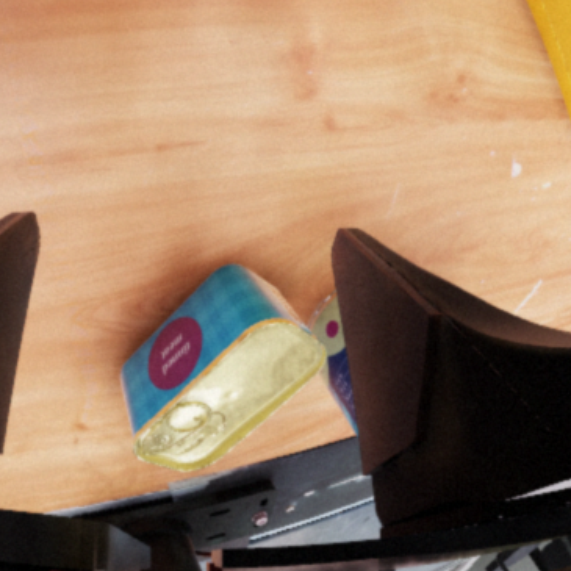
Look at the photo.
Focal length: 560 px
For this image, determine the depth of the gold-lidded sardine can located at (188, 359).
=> 24.4 centimeters
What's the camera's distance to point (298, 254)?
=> 28.3 centimeters
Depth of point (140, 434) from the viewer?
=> 23.8 centimeters
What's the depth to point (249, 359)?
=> 24.1 centimeters
